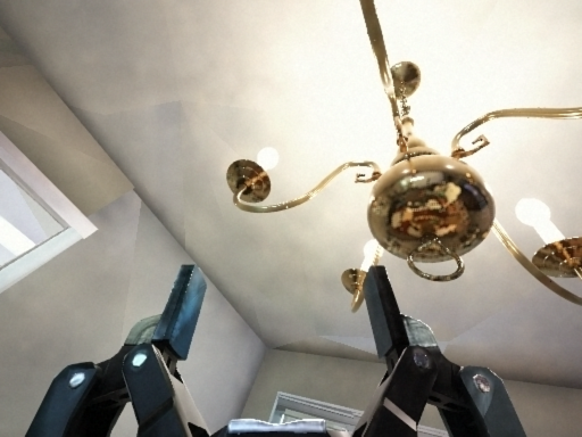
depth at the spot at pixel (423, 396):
3.1 inches
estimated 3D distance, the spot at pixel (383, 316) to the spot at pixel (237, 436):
2.6 inches
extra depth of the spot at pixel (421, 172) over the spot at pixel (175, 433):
6.0 inches
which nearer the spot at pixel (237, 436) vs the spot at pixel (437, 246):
the spot at pixel (237, 436)
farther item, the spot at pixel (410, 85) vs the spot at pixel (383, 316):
the spot at pixel (410, 85)
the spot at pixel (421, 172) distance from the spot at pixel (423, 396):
7.5 inches
